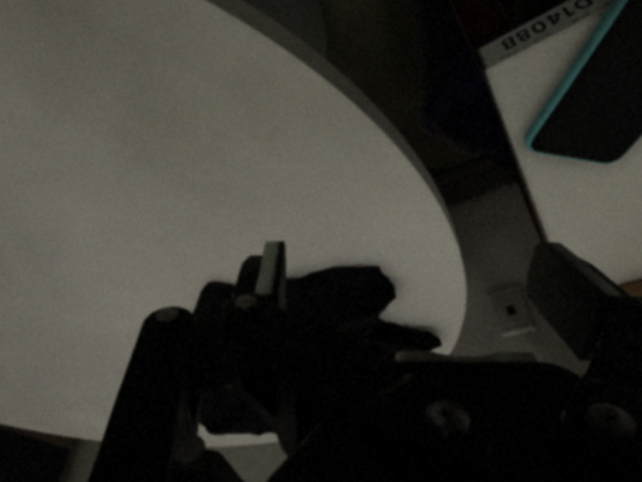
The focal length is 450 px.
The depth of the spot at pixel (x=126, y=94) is 28.6cm.
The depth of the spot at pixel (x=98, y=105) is 29.3cm.
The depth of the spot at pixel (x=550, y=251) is 14.6cm.
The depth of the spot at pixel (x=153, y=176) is 33.9cm.
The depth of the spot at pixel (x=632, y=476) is 6.7cm.
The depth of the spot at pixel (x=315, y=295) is 42.7cm.
